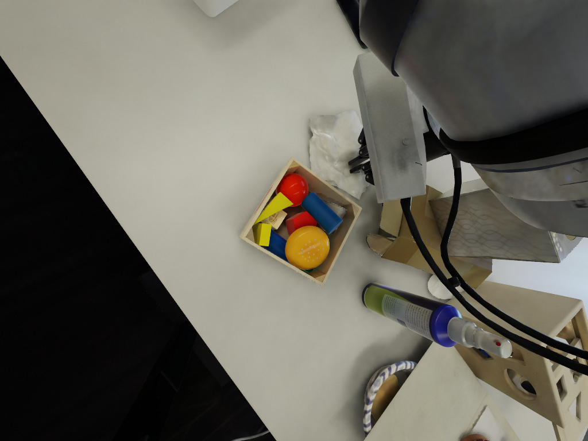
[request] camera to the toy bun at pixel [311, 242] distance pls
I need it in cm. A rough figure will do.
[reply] around 27 cm
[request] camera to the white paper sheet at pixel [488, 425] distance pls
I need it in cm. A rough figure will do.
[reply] around 38 cm
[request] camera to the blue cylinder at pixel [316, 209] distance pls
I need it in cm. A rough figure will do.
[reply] around 28 cm
